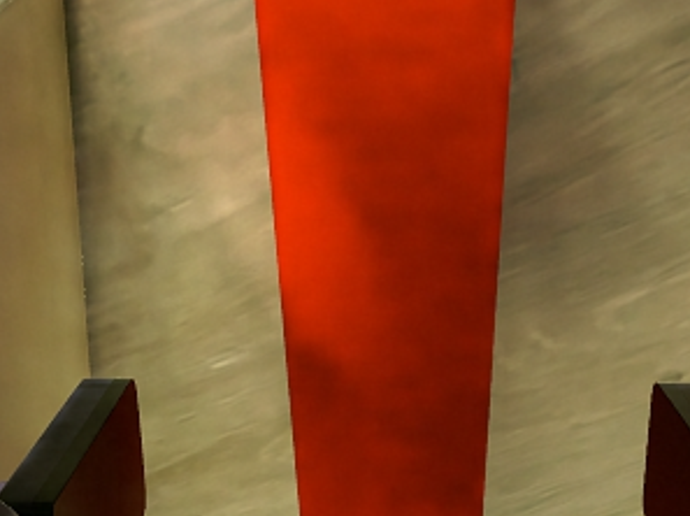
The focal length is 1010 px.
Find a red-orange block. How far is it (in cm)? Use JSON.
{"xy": [412, 342], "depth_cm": 21.8}
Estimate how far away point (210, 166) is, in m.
0.43
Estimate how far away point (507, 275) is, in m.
0.46
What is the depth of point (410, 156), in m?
0.19
